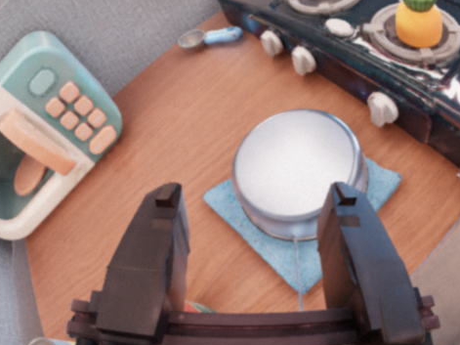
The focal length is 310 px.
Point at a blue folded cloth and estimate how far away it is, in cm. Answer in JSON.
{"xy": [224, 200], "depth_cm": 24.1}
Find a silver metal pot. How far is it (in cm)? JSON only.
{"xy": [271, 191], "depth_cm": 19.7}
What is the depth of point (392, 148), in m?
0.219
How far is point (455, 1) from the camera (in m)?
0.210
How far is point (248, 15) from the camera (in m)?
0.318
